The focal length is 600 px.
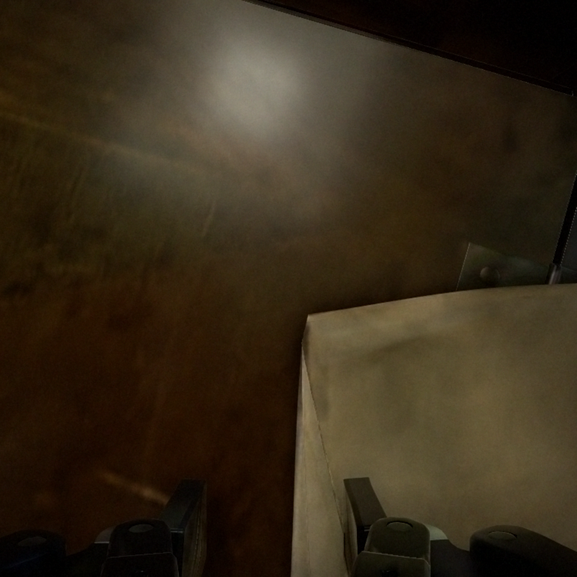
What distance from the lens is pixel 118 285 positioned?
193 millimetres

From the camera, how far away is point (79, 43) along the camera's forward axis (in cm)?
19.8

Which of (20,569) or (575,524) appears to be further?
(575,524)

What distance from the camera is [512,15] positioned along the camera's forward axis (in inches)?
40.99

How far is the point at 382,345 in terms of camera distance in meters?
0.184

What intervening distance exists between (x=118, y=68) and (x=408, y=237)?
0.361 ft

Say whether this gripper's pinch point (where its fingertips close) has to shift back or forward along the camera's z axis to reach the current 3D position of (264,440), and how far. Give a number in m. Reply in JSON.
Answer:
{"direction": "forward", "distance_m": 0.025}

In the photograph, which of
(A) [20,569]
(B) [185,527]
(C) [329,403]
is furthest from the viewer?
(C) [329,403]

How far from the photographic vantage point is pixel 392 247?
19.3 cm

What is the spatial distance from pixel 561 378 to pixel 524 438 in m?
0.022

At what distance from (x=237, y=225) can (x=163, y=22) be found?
0.072 meters

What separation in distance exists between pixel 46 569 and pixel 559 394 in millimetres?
153

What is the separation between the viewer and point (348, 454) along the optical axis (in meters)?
0.182

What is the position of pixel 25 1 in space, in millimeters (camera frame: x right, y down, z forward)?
(-88, -96, 199)

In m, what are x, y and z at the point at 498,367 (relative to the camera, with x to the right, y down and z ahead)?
(0.066, 0.024, 0.187)

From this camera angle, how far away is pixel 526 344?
188mm

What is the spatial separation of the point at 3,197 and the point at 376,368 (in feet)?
0.432

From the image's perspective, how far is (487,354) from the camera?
0.186 metres

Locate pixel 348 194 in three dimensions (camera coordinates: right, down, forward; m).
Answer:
(0.019, -0.031, 0.194)

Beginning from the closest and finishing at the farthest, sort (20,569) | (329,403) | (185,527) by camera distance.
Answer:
1. (20,569)
2. (185,527)
3. (329,403)

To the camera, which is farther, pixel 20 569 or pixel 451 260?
pixel 451 260

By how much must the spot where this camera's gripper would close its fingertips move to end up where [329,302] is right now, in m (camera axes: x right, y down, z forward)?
(0.017, -0.057, 0.028)

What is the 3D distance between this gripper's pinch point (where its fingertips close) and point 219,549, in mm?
35

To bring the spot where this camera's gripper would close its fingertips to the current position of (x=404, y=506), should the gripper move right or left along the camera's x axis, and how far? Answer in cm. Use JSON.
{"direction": "right", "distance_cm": 3.9}

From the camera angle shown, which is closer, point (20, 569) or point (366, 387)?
point (20, 569)

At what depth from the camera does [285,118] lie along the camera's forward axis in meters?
0.196

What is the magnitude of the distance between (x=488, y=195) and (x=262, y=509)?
0.124m
